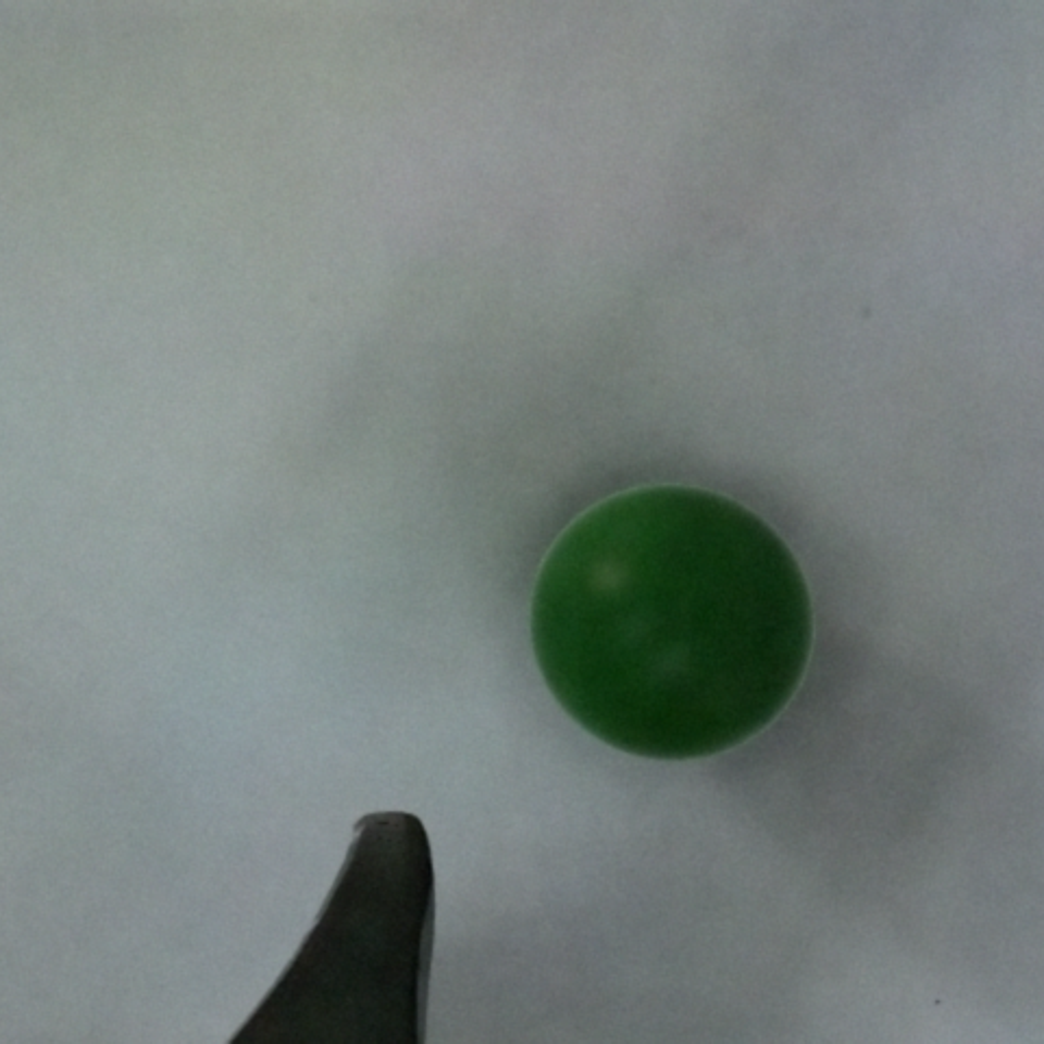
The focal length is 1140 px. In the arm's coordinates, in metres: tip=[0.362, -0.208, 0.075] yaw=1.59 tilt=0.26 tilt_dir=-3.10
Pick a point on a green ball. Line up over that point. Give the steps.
Green ball: pixel (686, 644)
Spot straight below the gripper: (667, 755)
Gap right in the picture ≈ -0.001 m
Gap up in the picture ≈ 0.018 m
Picture right, in the arm's axes = (cos(yaw), sin(yaw)) = (cos(1.59), sin(1.59)) = (-0.019, 1.000)
Picture up, in the arm's axes = (-sin(yaw), cos(yaw)) = (-1.000, -0.019)
Move = gap right · picture right + gap up · picture up = -0.001 · (-0.019, 1.000) + 0.018 · (-1.000, -0.019) = (-0.018, -0.001) m
Target = tip + move = (0.362, -0.208) + (-0.018, -0.001) = (0.344, -0.209) m
Length of the move = √((-0.018)² + (-0.001)²) = 0.018 m
Lined up before the move (within 0.02 m)? 0.018 < 0.02, so yes
